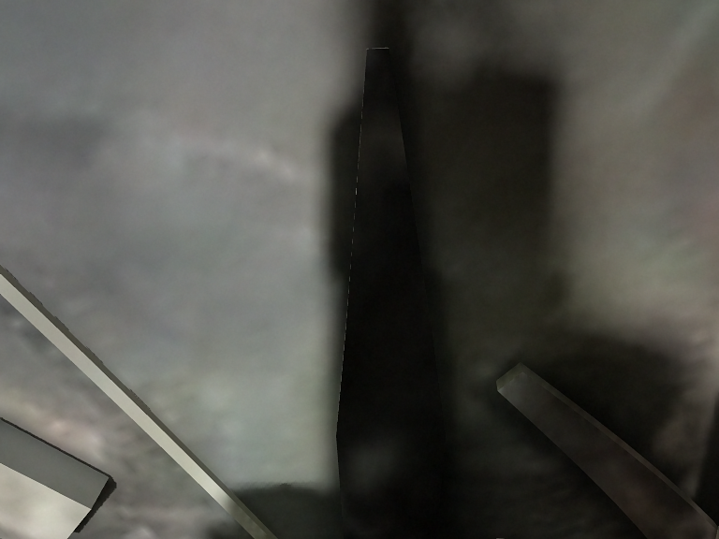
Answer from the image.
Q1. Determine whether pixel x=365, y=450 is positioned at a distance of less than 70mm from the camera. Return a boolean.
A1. false

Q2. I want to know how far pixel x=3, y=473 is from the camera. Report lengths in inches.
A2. 3.9in

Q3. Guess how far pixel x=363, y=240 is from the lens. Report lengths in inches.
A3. 3.3in

